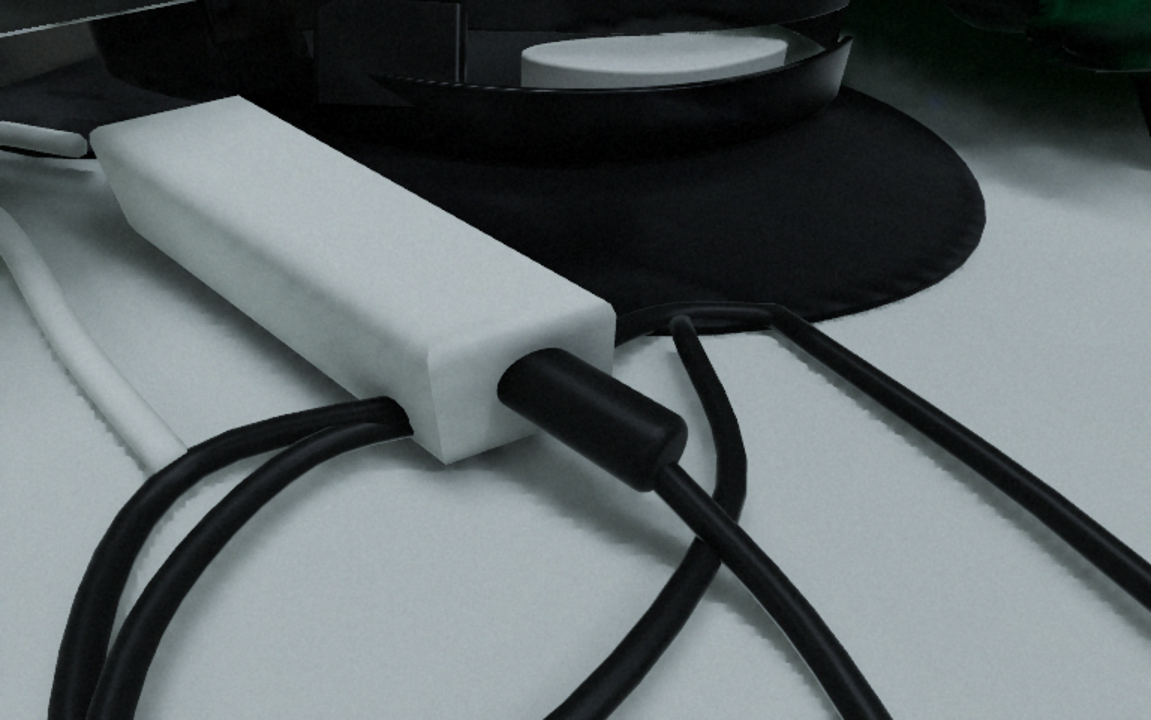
Estimate the charger @ 182,173's real width, not how big it looks in the image. Measure in meters. Just the number.
0.034
Checking: how far is the charger @ 182,173 from my camera right now, in meters? Just the number.
0.127
